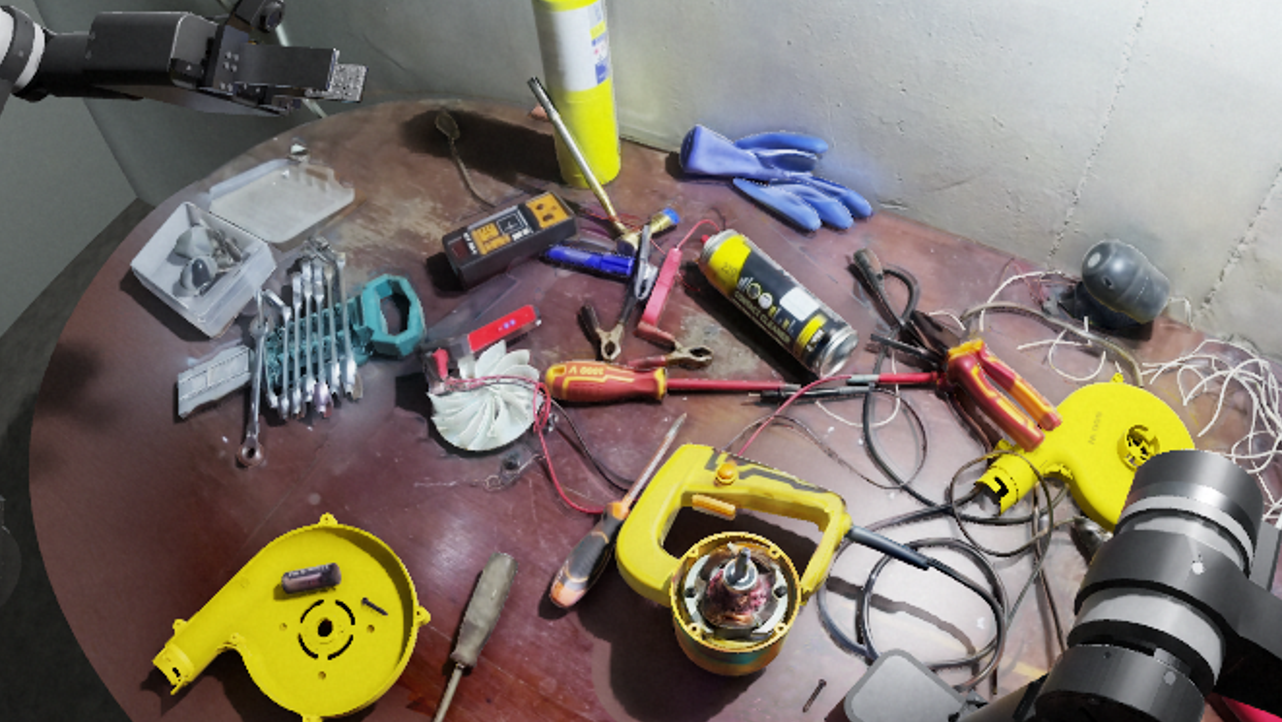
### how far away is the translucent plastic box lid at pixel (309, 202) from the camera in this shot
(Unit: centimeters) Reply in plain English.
The picture puts the translucent plastic box lid at pixel (309, 202) at a depth of 85 cm.

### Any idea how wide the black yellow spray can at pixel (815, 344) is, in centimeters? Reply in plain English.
The true width of the black yellow spray can at pixel (815, 344) is 5 cm.

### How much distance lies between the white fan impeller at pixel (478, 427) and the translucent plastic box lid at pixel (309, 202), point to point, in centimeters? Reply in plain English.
The distance separating the white fan impeller at pixel (478, 427) and the translucent plastic box lid at pixel (309, 202) is roughly 42 cm.

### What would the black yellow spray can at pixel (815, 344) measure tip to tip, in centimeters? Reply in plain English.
The span of the black yellow spray can at pixel (815, 344) along its longest direction is 18 cm.

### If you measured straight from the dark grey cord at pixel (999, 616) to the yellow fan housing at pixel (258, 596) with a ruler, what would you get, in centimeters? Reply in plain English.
The vector from the dark grey cord at pixel (999, 616) to the yellow fan housing at pixel (258, 596) has a length of 57 cm.

